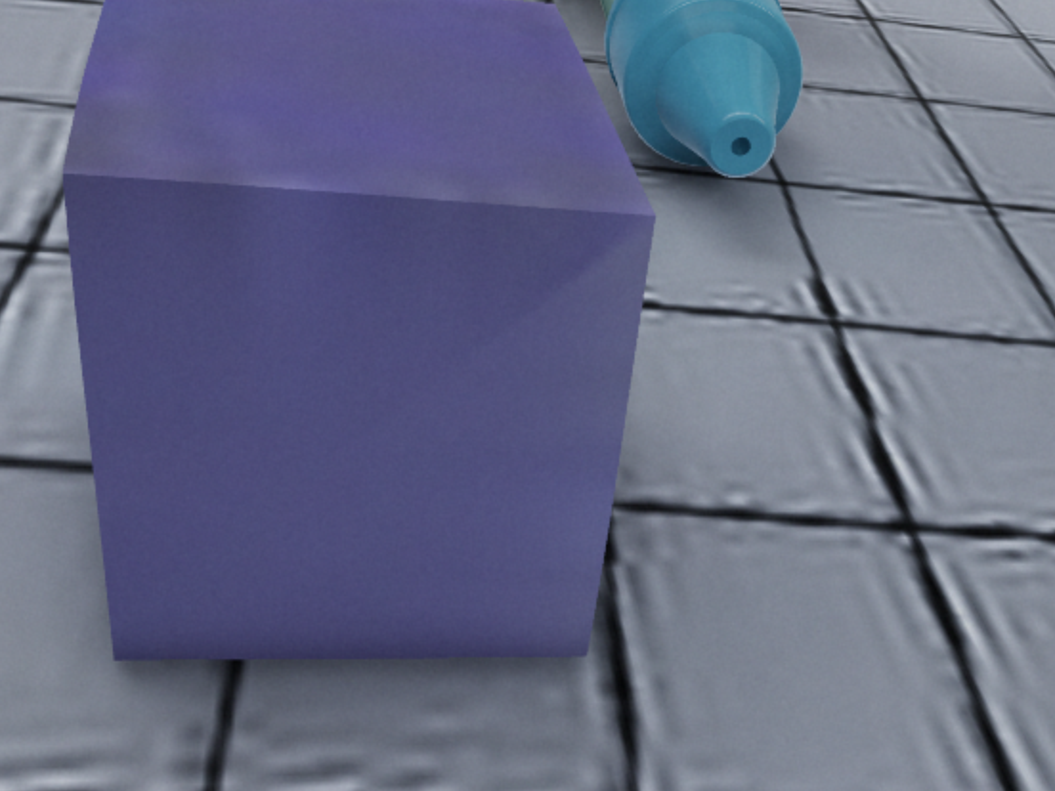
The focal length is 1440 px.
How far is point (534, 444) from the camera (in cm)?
13.5
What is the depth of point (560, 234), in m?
0.123
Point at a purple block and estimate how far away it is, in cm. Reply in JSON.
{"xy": [299, 165], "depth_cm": 12.0}
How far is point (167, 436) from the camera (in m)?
0.128
